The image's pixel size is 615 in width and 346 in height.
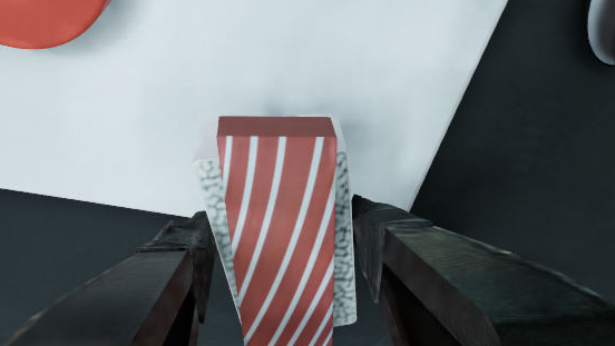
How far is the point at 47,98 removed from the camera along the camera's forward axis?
6.56 inches

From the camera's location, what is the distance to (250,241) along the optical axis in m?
0.12

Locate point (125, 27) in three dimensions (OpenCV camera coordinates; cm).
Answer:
(-5.6, -4.4, 15.7)

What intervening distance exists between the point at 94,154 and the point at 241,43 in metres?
0.07

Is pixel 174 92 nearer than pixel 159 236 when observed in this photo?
No

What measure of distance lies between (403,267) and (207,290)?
0.05 m

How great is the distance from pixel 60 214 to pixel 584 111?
204 mm

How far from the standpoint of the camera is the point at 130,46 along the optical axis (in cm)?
16.0

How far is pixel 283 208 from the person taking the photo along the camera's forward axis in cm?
11.7

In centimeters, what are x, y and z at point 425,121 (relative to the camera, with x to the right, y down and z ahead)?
(4.2, -1.8, 18.4)

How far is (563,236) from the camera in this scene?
0.23 m

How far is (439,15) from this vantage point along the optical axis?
165 mm

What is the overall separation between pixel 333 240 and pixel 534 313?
5.6 cm

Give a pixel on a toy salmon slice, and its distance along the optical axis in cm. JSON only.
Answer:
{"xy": [299, 221], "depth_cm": 12.0}

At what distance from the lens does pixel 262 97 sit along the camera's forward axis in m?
0.17

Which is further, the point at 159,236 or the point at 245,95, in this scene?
the point at 245,95

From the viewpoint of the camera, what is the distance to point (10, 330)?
0.23 m
